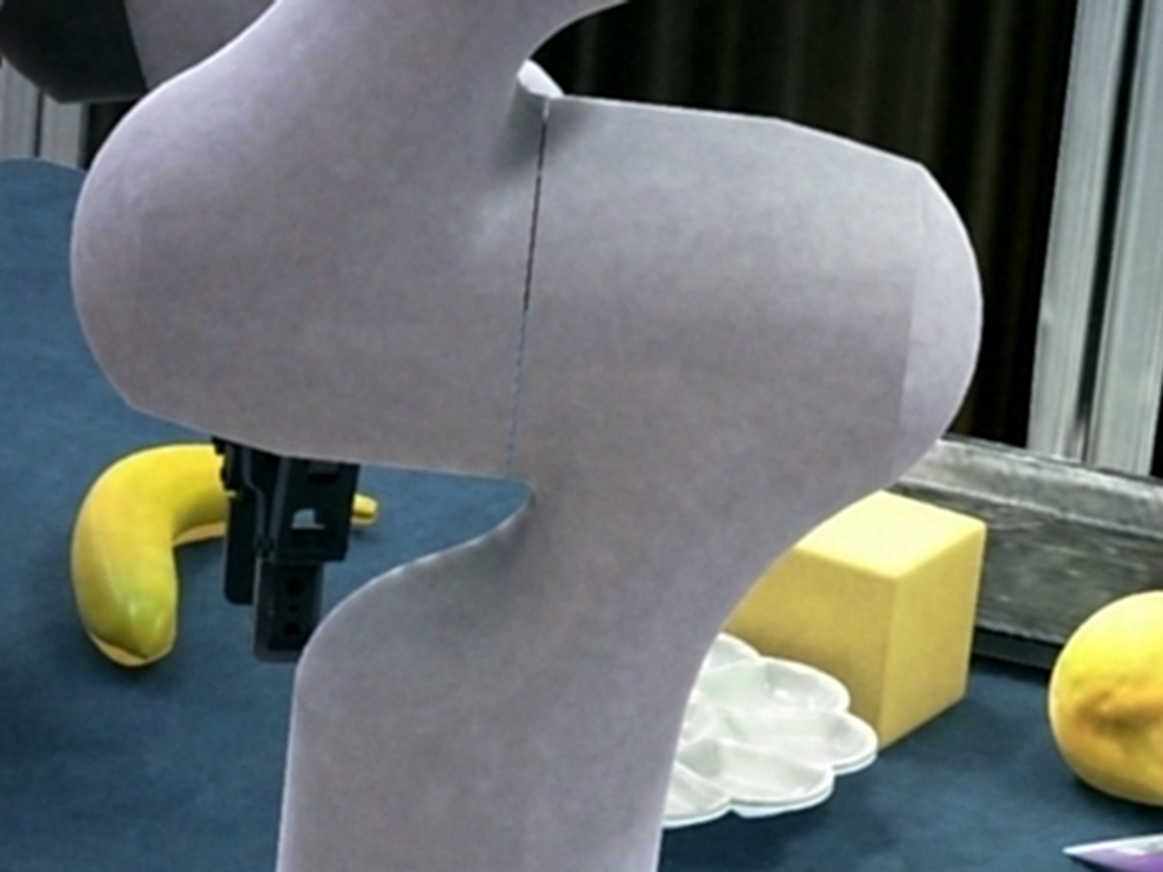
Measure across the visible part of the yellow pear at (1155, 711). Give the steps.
True size ~ 7.5 cm
Opposite edges: (1154, 592), (1156, 804)
Size in the image = sqrt((1156 - 1154)**2 + (804 - 592)**2) = 212 px
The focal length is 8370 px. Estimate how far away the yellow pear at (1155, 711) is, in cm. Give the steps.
Distance from the camera = focal length * true size / size in the image = 8370 * 7.5 / 212 = 296.1 cm
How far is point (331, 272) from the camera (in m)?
2.317
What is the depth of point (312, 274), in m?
2.318
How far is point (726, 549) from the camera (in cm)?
236.3
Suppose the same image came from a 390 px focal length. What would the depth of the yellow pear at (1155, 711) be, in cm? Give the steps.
Distance from the camera = focal length * true size / size in the image = 390 * 7.5 / 212 = 13.8 cm
